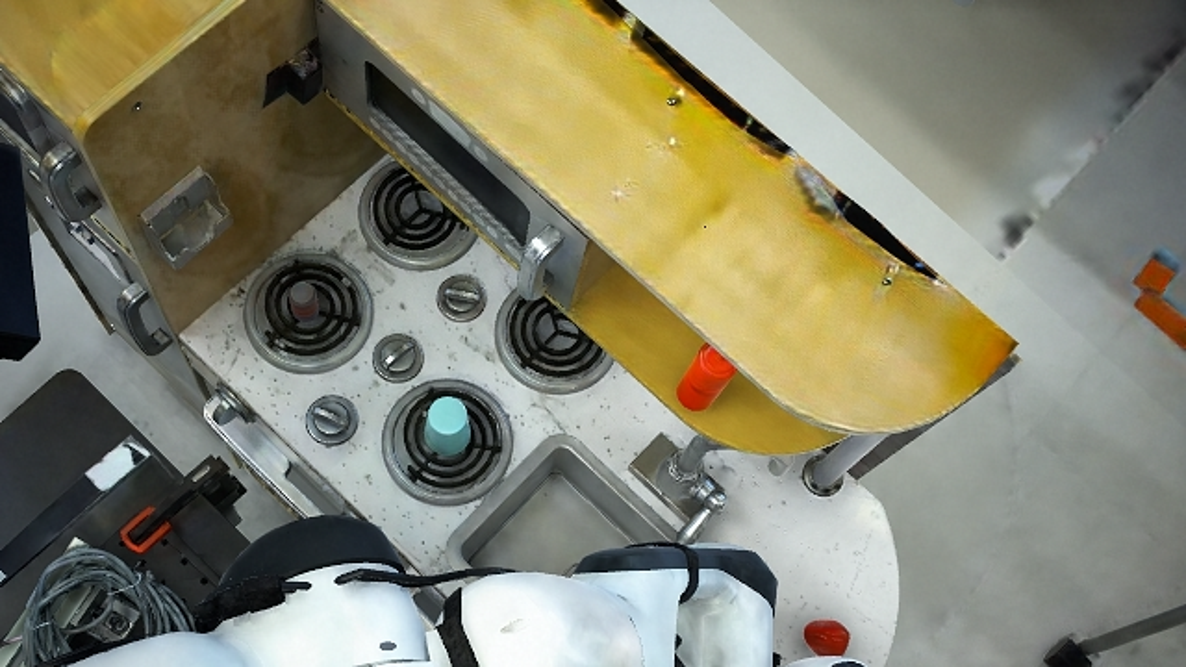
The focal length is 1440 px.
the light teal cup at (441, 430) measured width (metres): 0.04
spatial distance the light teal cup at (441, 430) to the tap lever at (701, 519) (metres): 0.28
